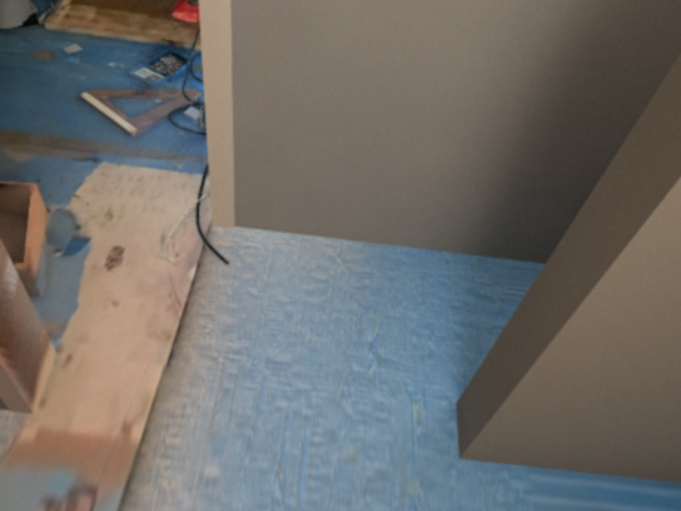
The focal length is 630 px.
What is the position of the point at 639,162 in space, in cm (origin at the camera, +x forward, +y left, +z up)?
(72.4, -33.8, 10.6)

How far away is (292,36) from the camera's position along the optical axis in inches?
44.80

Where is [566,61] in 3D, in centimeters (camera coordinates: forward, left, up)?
(115.1, -40.9, 35.1)

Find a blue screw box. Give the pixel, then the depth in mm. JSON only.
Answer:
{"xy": [138, 74], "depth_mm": 1832}

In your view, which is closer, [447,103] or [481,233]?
[447,103]

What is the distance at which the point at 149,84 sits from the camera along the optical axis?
1793mm

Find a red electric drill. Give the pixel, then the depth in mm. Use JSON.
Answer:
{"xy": [188, 5], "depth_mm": 1980}

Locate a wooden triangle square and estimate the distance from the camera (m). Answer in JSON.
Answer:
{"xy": [159, 113], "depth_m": 1.776}

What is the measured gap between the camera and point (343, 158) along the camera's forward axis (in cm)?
137.4

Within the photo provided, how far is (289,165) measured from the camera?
140.1 cm

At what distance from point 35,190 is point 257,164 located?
0.516 metres

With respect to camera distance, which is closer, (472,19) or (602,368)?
(602,368)

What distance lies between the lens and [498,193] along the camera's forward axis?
143.5 centimetres

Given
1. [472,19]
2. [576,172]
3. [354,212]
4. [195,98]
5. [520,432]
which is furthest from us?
[195,98]

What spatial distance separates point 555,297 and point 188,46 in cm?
150.2

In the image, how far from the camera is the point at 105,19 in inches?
78.11

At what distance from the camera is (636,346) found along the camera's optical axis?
90.6cm

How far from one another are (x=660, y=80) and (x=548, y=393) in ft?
2.016

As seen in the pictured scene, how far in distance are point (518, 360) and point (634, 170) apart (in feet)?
1.312

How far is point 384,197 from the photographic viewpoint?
146.5 cm
